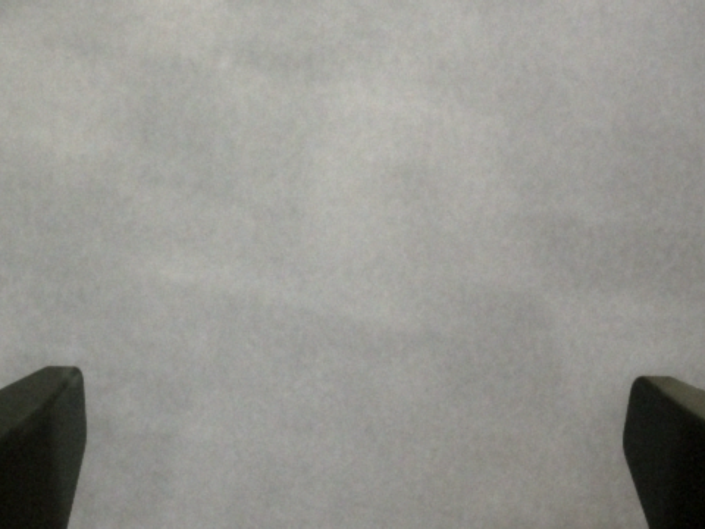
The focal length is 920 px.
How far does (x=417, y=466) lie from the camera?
0.19 meters

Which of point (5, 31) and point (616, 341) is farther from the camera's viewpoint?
point (616, 341)

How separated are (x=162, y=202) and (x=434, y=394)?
0.07 m

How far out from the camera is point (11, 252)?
0.17 meters

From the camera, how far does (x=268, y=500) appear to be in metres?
0.19

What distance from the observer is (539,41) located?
0.18m

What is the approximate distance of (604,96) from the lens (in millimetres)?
184

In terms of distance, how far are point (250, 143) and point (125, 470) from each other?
7.0 centimetres

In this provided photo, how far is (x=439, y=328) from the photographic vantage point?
0.613ft

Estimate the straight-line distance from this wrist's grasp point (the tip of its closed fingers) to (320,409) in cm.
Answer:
7.6

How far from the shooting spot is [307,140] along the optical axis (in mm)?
178

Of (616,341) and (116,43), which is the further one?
(616,341)

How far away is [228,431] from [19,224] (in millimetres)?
58

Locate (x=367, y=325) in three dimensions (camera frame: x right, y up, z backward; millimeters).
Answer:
(3, -12, -185)

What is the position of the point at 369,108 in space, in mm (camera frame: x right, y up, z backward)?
(3, 31, -179)

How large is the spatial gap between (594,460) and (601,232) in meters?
0.05

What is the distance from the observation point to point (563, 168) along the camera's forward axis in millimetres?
185

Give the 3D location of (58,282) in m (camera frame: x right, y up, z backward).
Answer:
(-0.057, -0.004, -0.176)

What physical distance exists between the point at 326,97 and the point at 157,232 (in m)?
0.04

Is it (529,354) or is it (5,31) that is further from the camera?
(529,354)

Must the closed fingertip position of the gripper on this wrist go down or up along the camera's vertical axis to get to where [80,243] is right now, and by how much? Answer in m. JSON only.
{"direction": "up", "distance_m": 0.022}

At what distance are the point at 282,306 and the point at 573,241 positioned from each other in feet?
0.20

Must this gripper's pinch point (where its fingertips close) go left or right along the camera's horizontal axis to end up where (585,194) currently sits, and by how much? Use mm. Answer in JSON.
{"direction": "right", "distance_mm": 46}

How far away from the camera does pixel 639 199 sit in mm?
188

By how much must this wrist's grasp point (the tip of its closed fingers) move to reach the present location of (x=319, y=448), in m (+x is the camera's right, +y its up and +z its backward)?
(-0.007, -0.020, -0.076)
